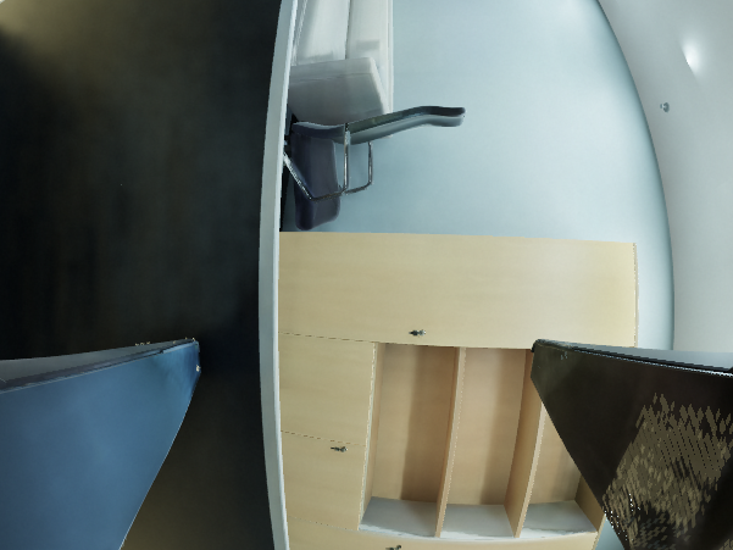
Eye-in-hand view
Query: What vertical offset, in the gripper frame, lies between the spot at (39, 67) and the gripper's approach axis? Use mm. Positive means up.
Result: +105
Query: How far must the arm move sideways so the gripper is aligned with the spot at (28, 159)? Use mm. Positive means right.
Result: -125
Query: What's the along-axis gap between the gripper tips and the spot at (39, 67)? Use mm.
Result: 14
